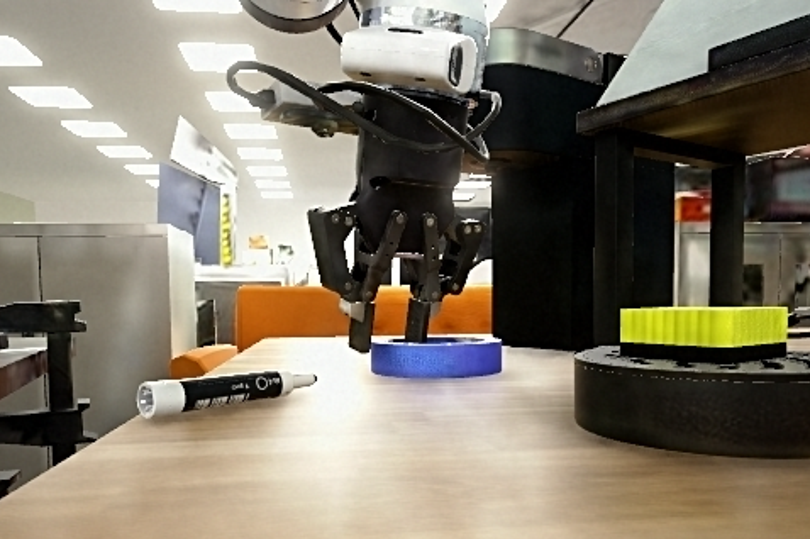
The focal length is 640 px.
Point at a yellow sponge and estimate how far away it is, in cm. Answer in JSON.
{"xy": [737, 327], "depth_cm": 25.1}
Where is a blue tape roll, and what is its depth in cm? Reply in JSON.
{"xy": [419, 363], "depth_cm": 46.4}
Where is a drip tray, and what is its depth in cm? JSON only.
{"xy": [614, 395], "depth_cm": 25.4}
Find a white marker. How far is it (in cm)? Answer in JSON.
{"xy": [221, 395], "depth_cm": 34.6}
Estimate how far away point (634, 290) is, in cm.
70.6
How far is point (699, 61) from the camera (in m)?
0.446
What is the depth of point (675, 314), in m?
0.265
